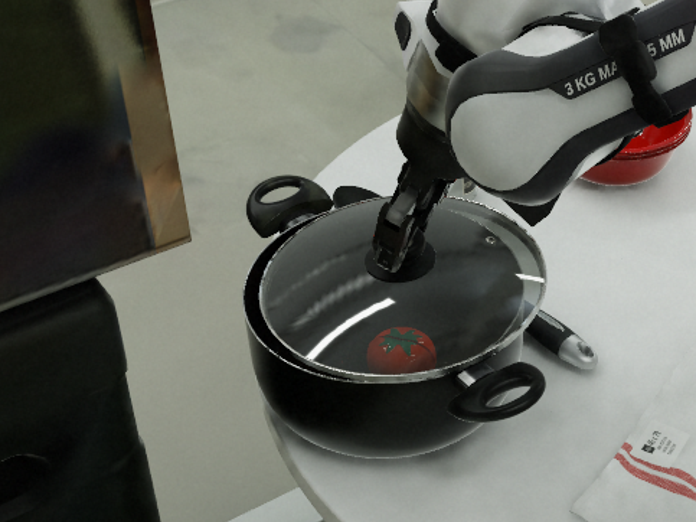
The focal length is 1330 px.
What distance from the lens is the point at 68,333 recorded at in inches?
40.16

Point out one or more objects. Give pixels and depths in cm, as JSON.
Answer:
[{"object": "red bowl", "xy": [617, 173], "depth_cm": 139.2}, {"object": "black cooking pot", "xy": [329, 423], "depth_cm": 110.4}, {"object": "black serving spoon", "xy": [545, 323], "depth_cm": 122.1}, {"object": "glass pot lid", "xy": [362, 329], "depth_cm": 108.0}]

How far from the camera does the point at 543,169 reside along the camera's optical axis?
80.2 centimetres

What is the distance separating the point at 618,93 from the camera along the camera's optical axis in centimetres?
75.1

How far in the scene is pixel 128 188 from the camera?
1005 millimetres

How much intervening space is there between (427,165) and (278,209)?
0.910ft

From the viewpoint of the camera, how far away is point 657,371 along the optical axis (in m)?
1.201

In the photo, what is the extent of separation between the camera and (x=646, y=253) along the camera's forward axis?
1335 millimetres

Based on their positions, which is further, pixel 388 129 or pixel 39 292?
pixel 388 129

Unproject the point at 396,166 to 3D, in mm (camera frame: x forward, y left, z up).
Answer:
(1481, -55, 105)

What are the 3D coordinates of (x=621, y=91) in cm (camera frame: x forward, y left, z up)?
(74.9, -15.6, 9.6)

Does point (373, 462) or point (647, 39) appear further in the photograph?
point (373, 462)

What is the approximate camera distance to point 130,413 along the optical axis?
1.103 meters

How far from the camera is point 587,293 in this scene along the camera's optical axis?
4.238 ft

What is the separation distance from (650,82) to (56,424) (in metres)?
0.558

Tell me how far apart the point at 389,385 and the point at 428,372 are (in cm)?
3.6
